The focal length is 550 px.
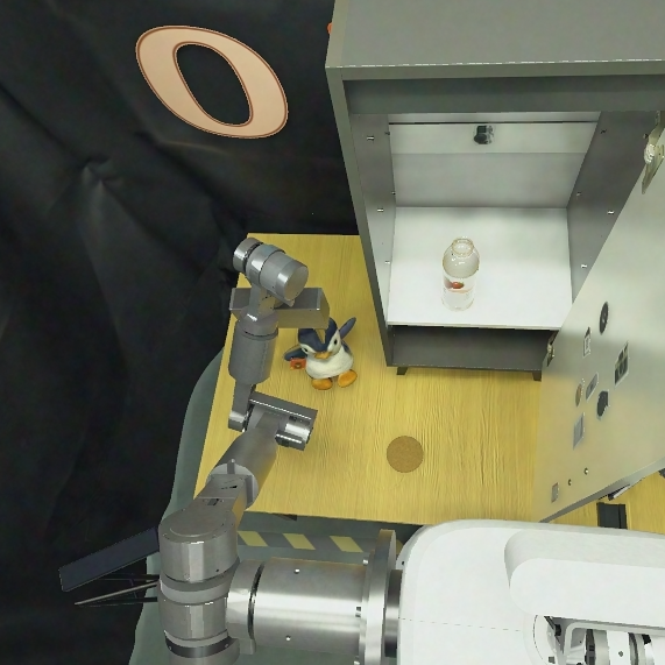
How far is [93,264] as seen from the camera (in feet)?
5.179

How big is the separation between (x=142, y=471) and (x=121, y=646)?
1.913 feet

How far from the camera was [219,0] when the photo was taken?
3.329 feet

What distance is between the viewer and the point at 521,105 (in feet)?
1.930

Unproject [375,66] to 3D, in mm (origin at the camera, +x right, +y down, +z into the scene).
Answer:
(44, -261, 552)

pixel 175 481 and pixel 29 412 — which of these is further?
pixel 175 481

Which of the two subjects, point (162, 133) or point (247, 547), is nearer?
point (162, 133)

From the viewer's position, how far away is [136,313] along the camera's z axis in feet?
5.925

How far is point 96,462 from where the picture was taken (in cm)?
166.0

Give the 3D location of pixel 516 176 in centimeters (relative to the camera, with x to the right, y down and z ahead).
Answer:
(37.3, -31.4, 109.6)

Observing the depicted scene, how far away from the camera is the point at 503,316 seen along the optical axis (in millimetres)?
1074

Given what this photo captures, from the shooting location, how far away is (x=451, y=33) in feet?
1.817

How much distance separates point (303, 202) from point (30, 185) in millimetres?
657

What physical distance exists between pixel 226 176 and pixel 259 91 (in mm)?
482

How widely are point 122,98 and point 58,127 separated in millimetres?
159

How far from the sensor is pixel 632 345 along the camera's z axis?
58.7 centimetres

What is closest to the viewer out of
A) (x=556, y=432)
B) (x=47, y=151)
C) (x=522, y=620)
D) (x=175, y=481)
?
(x=522, y=620)

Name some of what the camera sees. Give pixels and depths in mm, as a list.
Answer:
- brown round coaster (405, 457): 1313 mm
- clear plastic bottle (466, 276): 968 mm
